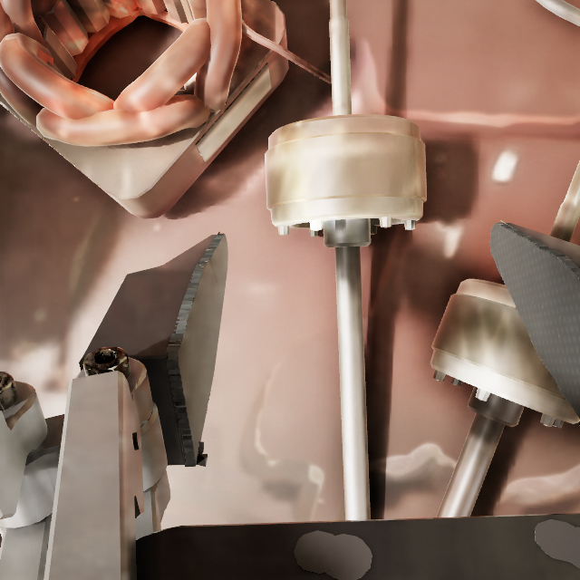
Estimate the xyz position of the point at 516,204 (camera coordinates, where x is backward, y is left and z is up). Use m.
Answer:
(-0.193, -0.075, 0.028)

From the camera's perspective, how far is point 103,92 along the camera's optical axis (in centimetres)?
20.3

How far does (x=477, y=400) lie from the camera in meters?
0.159

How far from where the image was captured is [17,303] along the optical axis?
0.195m

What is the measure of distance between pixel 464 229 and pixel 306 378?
0.072 meters

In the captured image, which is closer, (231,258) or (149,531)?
(149,531)

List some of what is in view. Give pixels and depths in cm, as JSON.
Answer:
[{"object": "motor rotor", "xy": [305, 162], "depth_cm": 15.3}]

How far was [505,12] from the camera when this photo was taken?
202 mm

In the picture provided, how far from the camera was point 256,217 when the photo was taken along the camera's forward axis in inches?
7.70

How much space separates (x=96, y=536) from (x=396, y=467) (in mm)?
153

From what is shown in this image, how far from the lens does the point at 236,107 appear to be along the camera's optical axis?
6.88 inches

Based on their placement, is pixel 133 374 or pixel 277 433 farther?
pixel 277 433

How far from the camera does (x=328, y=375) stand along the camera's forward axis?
0.188 m

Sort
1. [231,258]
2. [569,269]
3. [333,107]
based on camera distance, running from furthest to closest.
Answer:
1. [231,258]
2. [333,107]
3. [569,269]

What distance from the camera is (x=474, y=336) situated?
0.148m

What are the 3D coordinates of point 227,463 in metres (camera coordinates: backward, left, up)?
(-0.185, 0.020, -0.055)

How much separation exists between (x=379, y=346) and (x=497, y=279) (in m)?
0.044

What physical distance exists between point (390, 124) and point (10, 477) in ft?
0.406
